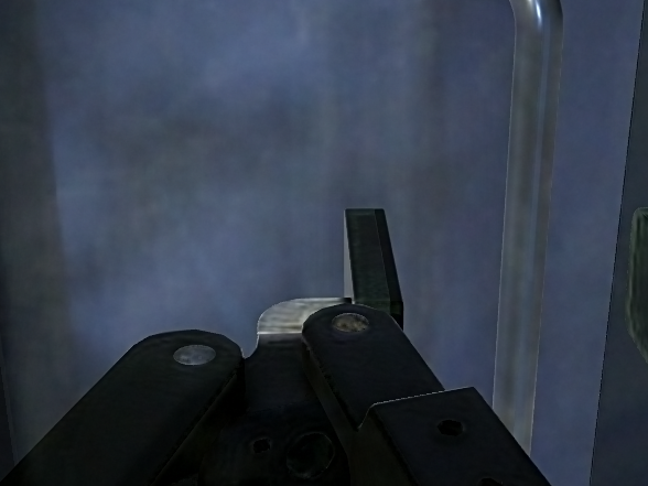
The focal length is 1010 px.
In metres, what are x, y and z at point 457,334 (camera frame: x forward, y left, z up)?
(0.223, -0.029, -0.020)

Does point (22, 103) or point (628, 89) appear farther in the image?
point (628, 89)

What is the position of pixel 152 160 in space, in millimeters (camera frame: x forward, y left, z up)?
(164, 28, 13)

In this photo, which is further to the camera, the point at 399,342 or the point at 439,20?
the point at 439,20

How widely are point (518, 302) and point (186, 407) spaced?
0.088 m

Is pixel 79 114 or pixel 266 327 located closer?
pixel 266 327

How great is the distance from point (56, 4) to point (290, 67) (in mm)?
43

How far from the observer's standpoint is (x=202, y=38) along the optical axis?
0.162m

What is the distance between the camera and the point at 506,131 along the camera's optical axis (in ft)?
0.696

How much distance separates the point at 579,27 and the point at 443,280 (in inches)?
2.41

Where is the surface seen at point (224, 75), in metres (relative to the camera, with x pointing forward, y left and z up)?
(0.167, 0.016, 0.028)

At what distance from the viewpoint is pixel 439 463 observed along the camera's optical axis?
0.089 m

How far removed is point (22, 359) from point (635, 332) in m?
0.099

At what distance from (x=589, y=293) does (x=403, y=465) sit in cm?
16.9

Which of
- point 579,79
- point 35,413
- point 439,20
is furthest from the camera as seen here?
point 579,79

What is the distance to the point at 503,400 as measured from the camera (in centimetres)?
18.7

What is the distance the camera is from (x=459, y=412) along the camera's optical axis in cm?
9.6

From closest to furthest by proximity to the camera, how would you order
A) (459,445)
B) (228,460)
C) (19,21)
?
(459,445) → (228,460) → (19,21)

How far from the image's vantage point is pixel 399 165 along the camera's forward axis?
0.646ft

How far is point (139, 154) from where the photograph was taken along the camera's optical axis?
16.2 cm

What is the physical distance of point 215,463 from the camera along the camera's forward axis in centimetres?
11.4

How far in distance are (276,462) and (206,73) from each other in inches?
2.85

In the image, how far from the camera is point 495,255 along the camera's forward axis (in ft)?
0.730
